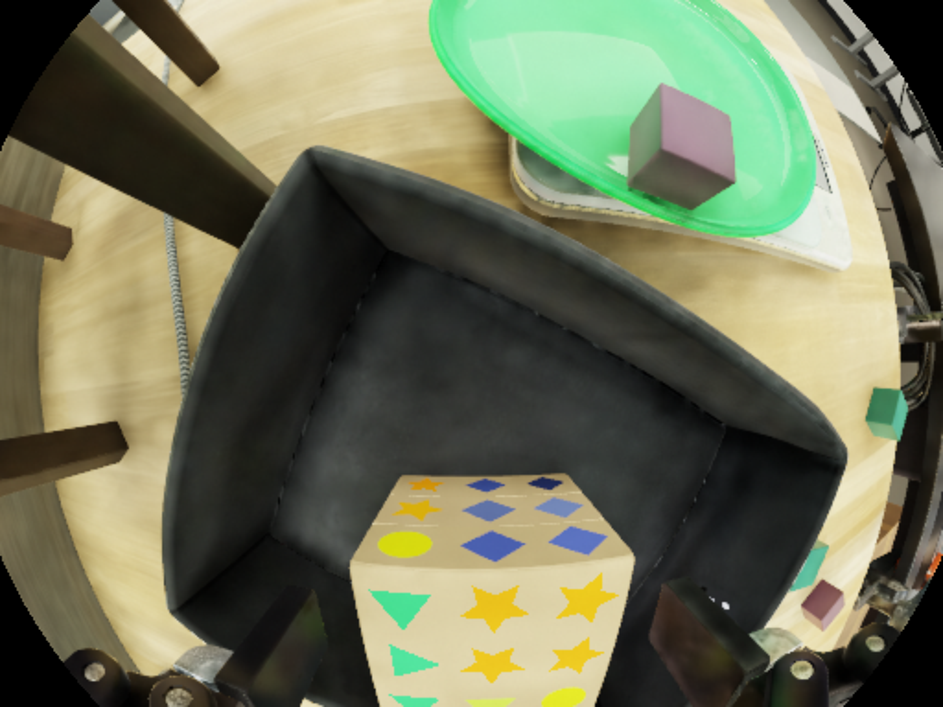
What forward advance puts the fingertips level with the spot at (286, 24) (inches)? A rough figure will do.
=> Approximately 2 inches.
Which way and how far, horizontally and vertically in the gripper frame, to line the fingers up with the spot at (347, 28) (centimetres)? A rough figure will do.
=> 7 centimetres left, 24 centimetres up.
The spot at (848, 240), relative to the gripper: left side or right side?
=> Right.
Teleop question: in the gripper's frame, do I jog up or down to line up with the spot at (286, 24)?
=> Up.
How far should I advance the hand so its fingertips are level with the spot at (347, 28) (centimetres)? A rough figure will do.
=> Approximately 5 centimetres.
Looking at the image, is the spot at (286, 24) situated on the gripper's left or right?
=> Left.
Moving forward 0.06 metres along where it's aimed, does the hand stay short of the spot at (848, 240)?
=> No.
